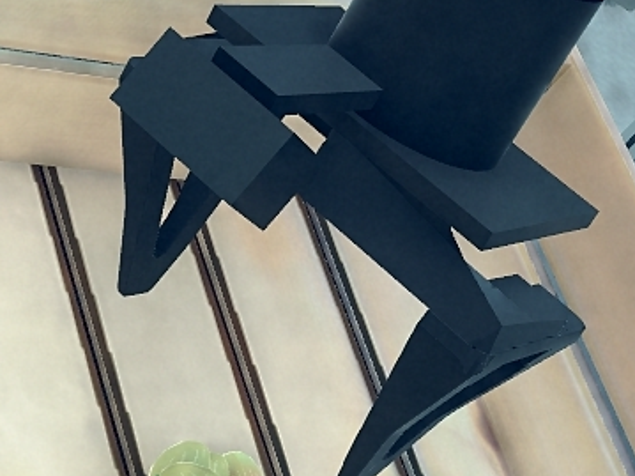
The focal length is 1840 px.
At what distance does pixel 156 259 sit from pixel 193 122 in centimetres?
14.0

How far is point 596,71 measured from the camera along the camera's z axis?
207.5 cm

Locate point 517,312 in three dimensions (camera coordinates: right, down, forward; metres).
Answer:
(0.051, 0.019, 0.474)

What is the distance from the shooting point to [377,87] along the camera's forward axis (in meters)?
0.462

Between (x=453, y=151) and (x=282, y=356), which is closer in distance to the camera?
(x=453, y=151)

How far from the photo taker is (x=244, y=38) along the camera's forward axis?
494mm

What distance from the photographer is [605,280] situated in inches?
32.37

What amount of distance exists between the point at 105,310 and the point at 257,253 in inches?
3.93

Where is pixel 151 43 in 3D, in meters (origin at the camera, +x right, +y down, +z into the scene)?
(-0.070, -0.082, 0.771)

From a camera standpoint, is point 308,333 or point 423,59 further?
point 308,333

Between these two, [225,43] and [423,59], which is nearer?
[423,59]

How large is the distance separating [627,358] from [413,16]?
1.219ft

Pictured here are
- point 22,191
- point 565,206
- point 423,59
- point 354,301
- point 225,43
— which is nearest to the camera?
point 423,59

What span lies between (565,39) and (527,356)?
9.0 centimetres

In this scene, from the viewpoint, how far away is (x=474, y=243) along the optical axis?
46.3 centimetres

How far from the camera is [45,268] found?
2.556 feet

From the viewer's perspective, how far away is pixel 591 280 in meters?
0.829

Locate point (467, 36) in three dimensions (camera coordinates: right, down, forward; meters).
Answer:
(0.038, -0.051, 0.467)

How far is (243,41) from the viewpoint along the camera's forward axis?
1.623ft

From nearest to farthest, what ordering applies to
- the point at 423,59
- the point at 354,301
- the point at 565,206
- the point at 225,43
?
the point at 423,59
the point at 565,206
the point at 225,43
the point at 354,301

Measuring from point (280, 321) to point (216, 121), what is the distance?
422 millimetres

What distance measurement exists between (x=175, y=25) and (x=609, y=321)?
23.2 centimetres

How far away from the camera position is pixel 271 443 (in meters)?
0.789
